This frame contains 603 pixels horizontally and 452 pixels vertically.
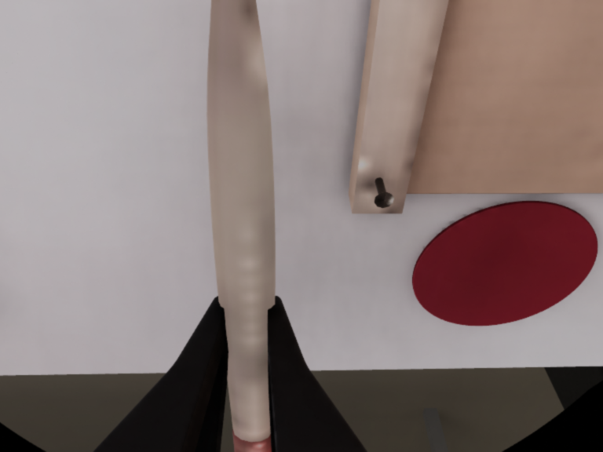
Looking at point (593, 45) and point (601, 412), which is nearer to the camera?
point (601, 412)

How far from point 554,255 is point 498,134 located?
3.34 inches

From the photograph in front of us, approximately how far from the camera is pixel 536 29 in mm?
168

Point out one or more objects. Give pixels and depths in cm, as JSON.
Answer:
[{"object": "red round coaster", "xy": [536, 251], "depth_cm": 24.2}]

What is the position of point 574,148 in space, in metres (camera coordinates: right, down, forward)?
(0.110, -0.031, 0.201)

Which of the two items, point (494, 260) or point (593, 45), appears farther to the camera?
point (494, 260)

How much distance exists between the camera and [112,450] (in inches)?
3.13

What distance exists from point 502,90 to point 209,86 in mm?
133

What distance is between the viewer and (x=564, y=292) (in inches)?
10.36

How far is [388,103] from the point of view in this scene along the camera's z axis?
169mm

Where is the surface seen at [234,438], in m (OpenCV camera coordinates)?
(-0.025, 0.078, 0.175)

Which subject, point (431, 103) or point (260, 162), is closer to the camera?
point (260, 162)

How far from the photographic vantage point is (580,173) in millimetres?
209

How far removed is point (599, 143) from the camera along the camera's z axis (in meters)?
0.200

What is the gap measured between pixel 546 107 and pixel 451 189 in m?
0.047

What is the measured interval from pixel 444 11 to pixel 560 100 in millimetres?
67

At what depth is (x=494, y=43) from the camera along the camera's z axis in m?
0.171

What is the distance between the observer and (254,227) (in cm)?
10.8
